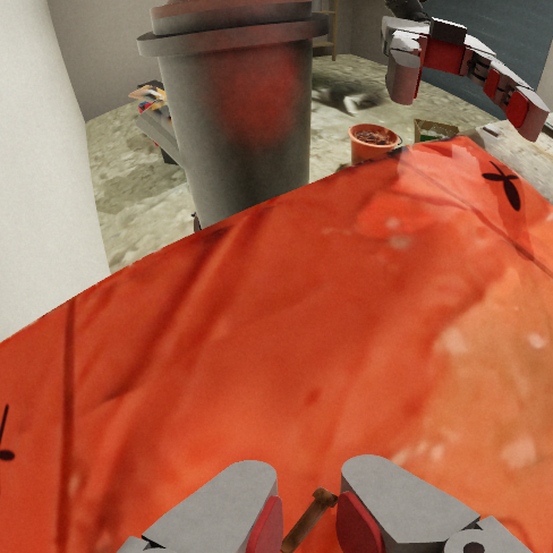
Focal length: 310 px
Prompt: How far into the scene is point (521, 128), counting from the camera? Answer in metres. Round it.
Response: Looks like 0.19 metres.

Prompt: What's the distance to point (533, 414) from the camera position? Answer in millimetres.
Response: 117 millimetres or so.

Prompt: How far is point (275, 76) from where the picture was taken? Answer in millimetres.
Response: Somewhere near 200 millimetres.

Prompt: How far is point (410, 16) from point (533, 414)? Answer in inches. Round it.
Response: My estimate is 23 inches.

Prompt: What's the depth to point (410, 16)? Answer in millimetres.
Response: Around 359 millimetres.

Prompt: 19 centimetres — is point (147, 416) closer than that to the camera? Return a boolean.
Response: True

